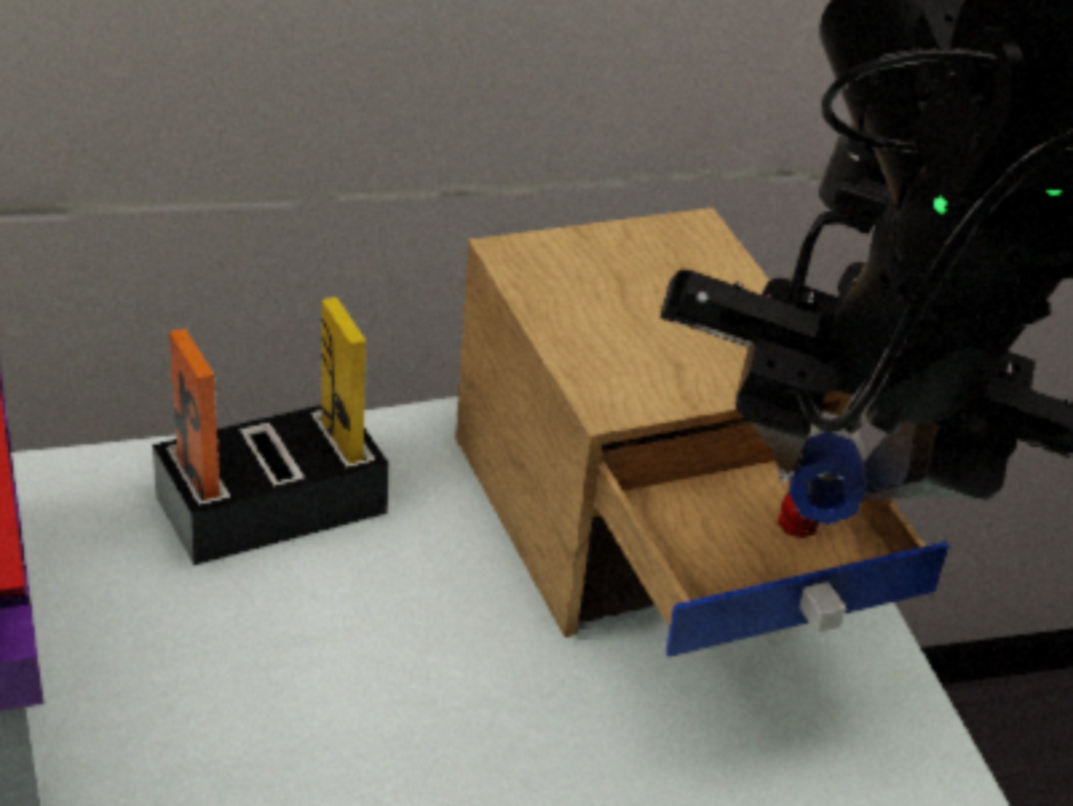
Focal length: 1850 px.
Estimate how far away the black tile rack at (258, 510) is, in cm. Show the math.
Real span ≈ 10.0 cm
Edges: (161, 508), (379, 449)
Span in the image = √((379 − 161)² + (508 − 449)²) = 226 px
Distance from the camera = focal length × real span ÷ span in the image = 1850 × 10.0 ÷ 226 = 81.9 cm
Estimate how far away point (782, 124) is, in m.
1.297
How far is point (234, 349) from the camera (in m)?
1.281
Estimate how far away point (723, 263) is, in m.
0.860
